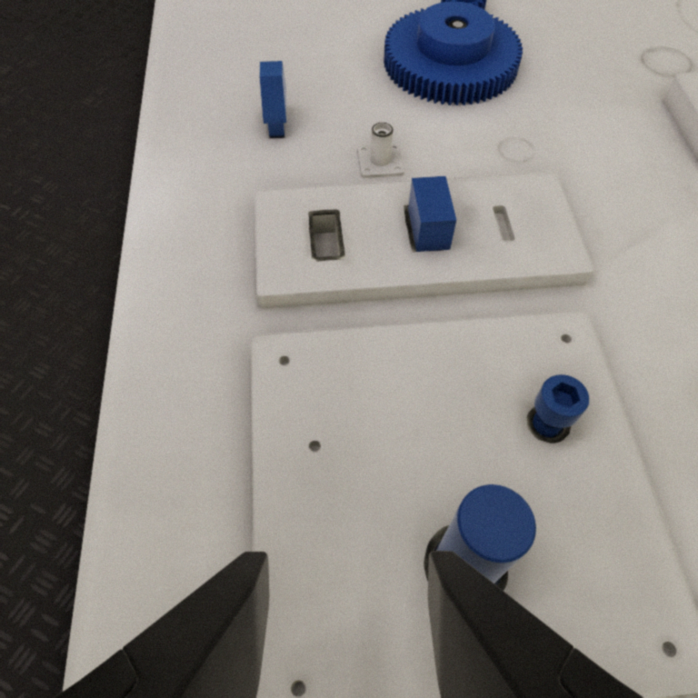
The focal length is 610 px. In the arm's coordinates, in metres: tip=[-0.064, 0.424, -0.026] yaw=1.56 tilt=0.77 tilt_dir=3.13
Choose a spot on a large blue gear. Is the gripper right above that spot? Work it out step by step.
Large blue gear: pixel (481, 67)
Where the gripper would land: (348, 621)
Gap right in the image ≈ 0.058 m
Gap up in the image ≈ 0.224 m
Image right, in the arm's axes = (cos(yaw), sin(yaw)) = (cos(1.56), sin(1.56)) = (0.011, 1.000)
Image up, in the arm's axes = (-sin(yaw), cos(yaw)) = (-1.000, 0.011)
Move = gap right × image right + gap up × image up = 0.058 × (0.011, 1.000) + 0.224 × (-1.000, 0.011) = (-0.223, 0.060) m
New position = tip + move = (-0.064, 0.424) + (-0.223, 0.060) = (-0.287, 0.484) m
Distance to move = √((-0.223)² + 0.060²) = 0.231 m
Lined up (within 0.02 m)? 0.231 ≥ 0.02, so no
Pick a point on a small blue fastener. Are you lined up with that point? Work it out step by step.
Small blue fastener: pixel (554, 401)
Where the gripper would land: (348, 621)
Gap right in the image ≈ 0.056 m
Gap up in the image ≈ 0.054 m
Image right, in the arm's axes = (cos(yaw), sin(yaw)) = (cos(1.56), sin(1.56)) = (0.011, 1.000)
Image up, in the arm's axes = (-sin(yaw), cos(yaw)) = (-1.000, 0.011)
Move = gap right × image right + gap up × image up = 0.056 × (0.011, 1.000) + 0.054 × (-1.000, 0.011) = (-0.053, 0.057) m
New position = tip + move = (-0.064, 0.424) + (-0.053, 0.057) = (-0.117, 0.481) m
Distance to move = √((-0.053)² + 0.057²) = 0.078 m
Lined up (within 0.02 m)? 0.078 ≥ 0.02, so no
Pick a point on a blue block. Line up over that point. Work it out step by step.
Blue block: pixel (275, 116)
Where the gripper would land: (348, 621)
Gap right in the image ≈ -0.030 m
Gap up in the image ≈ 0.188 m
Image right, in the arm's axes = (cos(yaw), sin(yaw)) = (cos(1.56), sin(1.56)) = (0.011, 1.000)
Image up, in the arm's axes = (-sin(yaw), cos(yaw)) = (-1.000, 0.011)
Move = gap right × image right + gap up × image up = -0.030 × (0.011, 1.000) + 0.188 × (-1.000, 0.011) = (-0.188, -0.028) m
New position = tip + move = (-0.064, 0.424) + (-0.188, -0.028) = (-0.252, 0.396) m
Distance to move = √((-0.188)² + (-0.028)²) = 0.190 m
Lined up already (within 0.02 m)? 0.190 ≥ 0.02, so no
